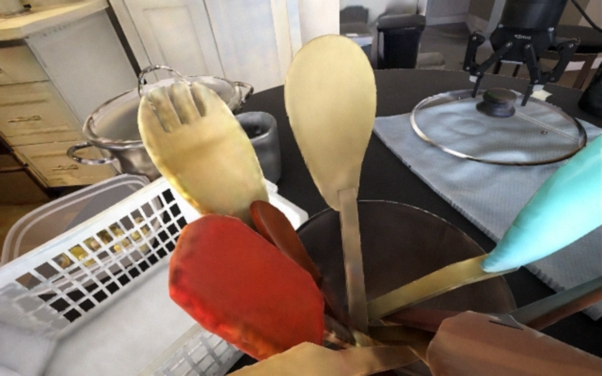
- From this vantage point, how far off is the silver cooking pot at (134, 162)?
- 42.5 centimetres
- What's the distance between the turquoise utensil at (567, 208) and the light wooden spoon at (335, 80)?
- 14.0 centimetres
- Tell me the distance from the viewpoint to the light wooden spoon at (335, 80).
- 19.4 centimetres
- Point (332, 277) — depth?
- 26.8 centimetres
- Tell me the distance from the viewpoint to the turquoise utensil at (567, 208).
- 10.7 centimetres
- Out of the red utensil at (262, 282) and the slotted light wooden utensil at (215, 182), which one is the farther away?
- the slotted light wooden utensil
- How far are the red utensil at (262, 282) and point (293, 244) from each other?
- 5.2 centimetres
